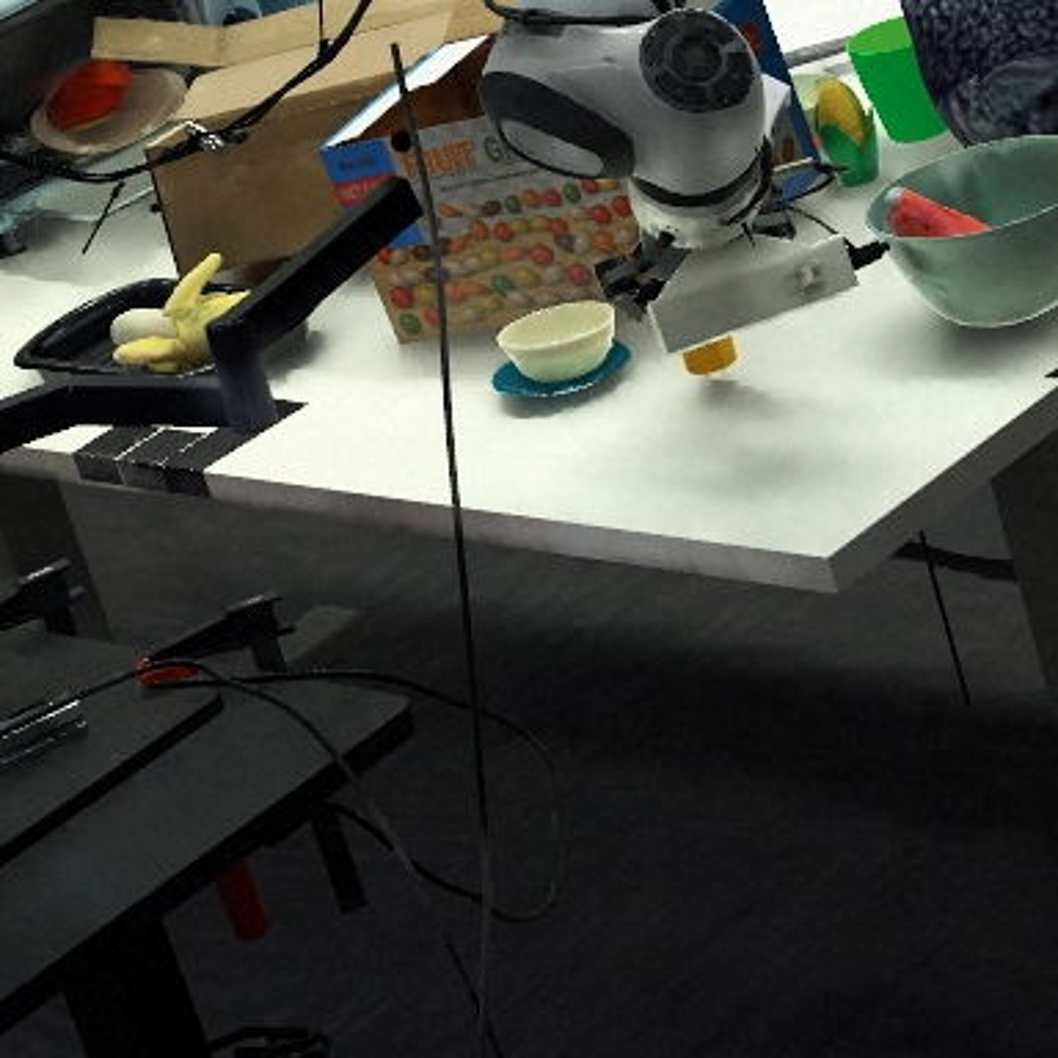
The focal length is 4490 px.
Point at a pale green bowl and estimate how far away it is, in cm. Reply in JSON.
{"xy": [1034, 208], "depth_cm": 309.4}
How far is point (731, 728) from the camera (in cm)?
436.1
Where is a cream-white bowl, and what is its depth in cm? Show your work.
Pixel: (555, 345)
Opposite edges: (509, 356), (614, 330)
Size in the image = √((614 - 509)² + (356 - 330)²) = 108 px
Physical size ≈ 7.5 cm
Depth = focal length · physical size / size in the image = 4490 · 7.5 / 108 = 311.8 cm
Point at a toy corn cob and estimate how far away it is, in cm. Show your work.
Pixel: (849, 144)
Opposite edges: (835, 80), (859, 187)
Size in the image = √((859 - 835)² + (187 - 80)²) = 110 px
Physical size ≈ 8.2 cm
Depth = focal length · physical size / size in the image = 4490 · 8.2 / 110 = 334.7 cm
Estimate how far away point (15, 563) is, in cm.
428.9
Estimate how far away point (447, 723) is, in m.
4.548
